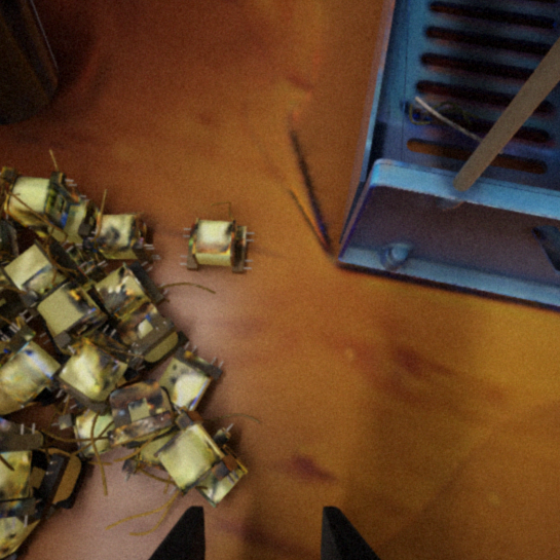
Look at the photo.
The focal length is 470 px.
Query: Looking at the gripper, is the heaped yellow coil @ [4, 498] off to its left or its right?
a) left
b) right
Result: a
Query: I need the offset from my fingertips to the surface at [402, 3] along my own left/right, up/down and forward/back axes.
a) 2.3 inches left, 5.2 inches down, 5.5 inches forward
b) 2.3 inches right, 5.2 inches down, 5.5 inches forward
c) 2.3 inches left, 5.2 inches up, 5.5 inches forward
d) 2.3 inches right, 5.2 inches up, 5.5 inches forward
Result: d
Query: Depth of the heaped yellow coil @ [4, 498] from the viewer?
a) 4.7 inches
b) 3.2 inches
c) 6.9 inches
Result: a
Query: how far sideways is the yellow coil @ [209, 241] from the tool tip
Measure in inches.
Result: 0.7 inches left
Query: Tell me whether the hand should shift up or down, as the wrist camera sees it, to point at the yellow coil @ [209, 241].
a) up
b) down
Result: a
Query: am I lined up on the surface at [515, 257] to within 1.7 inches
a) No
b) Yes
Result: a
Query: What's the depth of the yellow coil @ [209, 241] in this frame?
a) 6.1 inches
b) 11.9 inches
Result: a
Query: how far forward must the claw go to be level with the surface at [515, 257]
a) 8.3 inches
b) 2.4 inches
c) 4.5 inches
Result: b
